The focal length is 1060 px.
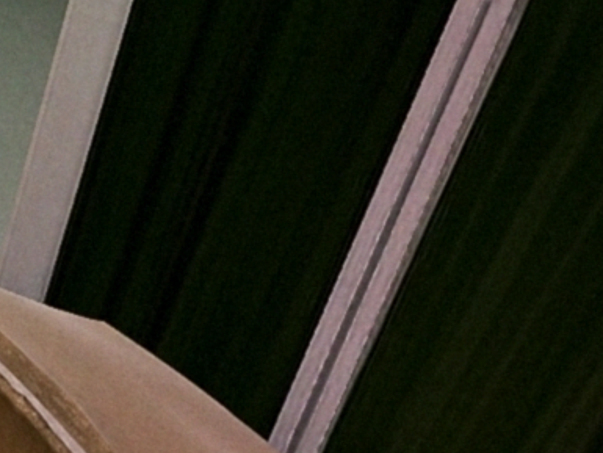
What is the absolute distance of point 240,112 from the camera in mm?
1002

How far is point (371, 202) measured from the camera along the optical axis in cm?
83.4

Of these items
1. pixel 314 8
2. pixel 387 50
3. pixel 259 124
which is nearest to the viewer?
pixel 387 50

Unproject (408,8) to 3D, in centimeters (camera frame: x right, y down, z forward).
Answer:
(8.2, -16.9, 82.0)

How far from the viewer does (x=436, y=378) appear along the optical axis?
2.610 ft

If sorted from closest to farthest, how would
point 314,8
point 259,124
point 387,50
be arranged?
1. point 387,50
2. point 314,8
3. point 259,124

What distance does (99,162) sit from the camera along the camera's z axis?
4.042 feet

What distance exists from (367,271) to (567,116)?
0.23 metres

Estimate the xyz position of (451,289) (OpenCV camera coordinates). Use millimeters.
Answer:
(111, 46, 790)

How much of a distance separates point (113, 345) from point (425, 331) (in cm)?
40.5

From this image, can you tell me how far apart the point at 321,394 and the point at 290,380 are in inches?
1.31

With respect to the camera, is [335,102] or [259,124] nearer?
[335,102]

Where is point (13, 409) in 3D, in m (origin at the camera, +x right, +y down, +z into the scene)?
(-0.088, 0.056, 0.327)

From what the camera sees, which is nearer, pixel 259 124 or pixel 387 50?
pixel 387 50

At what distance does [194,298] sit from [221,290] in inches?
2.08

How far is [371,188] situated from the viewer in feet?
2.77

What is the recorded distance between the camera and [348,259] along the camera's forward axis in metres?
0.85

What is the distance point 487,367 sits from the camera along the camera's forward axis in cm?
75.1

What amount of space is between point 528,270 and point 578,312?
5.2cm

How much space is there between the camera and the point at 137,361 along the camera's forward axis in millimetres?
439

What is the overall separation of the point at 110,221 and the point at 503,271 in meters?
0.58

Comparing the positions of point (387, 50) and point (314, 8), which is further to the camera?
point (314, 8)

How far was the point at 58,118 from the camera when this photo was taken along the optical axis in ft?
4.08
